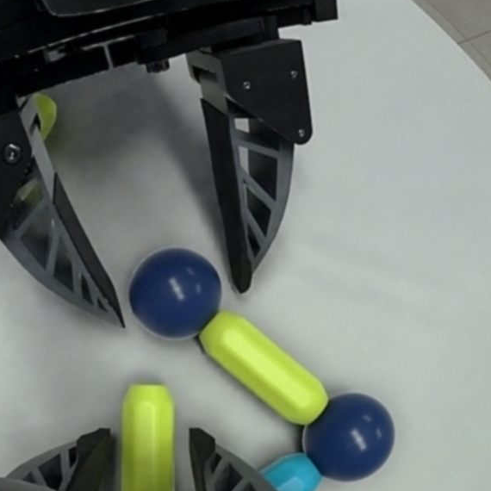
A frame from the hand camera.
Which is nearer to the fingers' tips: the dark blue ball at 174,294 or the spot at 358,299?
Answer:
the dark blue ball at 174,294
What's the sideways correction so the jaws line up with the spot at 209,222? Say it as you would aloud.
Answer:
two centimetres to the right
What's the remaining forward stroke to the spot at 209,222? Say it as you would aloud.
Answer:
five centimetres
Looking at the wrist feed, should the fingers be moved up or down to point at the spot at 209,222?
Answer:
up
